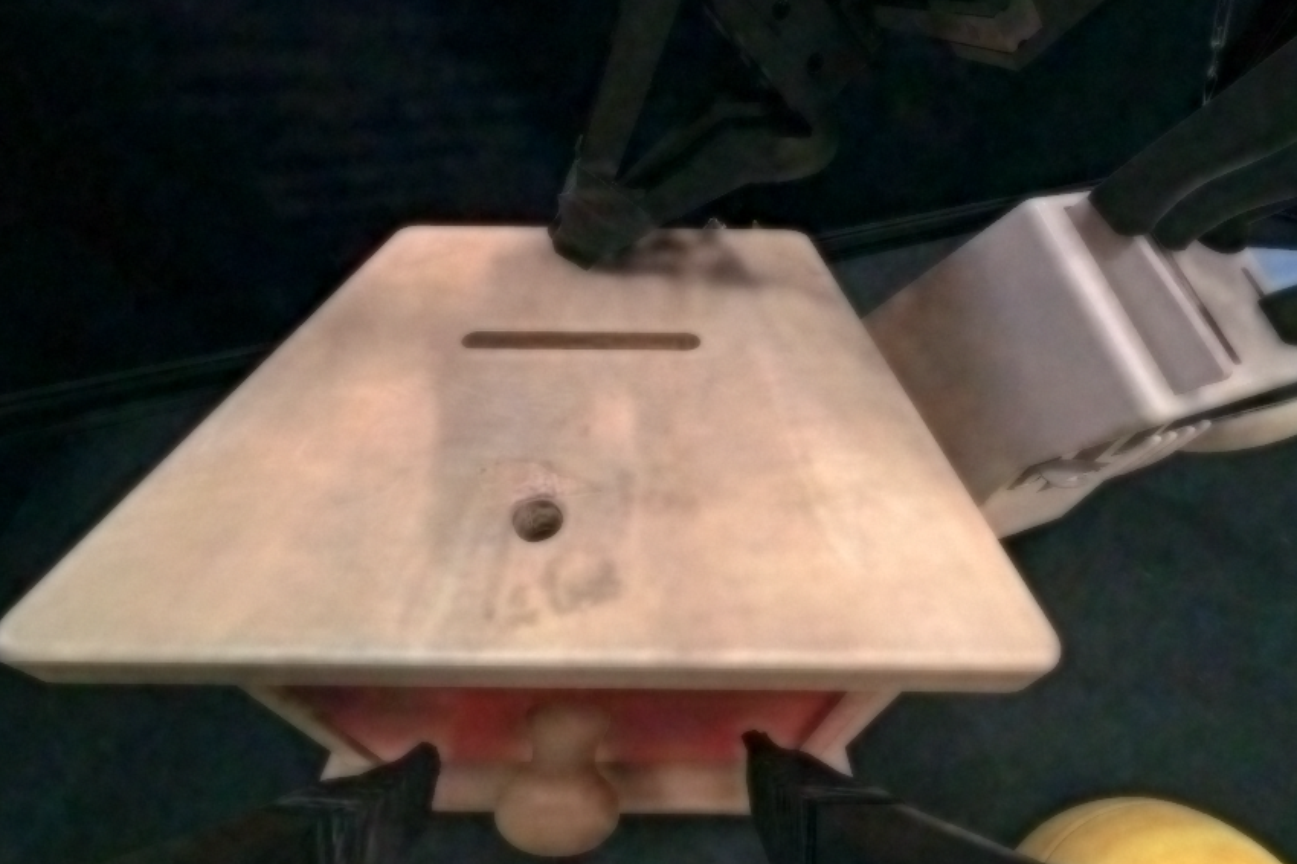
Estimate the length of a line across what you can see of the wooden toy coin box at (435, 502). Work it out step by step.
Real size ≈ 15.8 cm
Edges: (315, 310), (630, 813)
Size in the image = sqrt((630 - 315)^2 + (813 - 310)^2) = 593 px
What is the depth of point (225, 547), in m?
0.075
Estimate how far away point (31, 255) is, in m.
0.217
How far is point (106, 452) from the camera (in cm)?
23.7
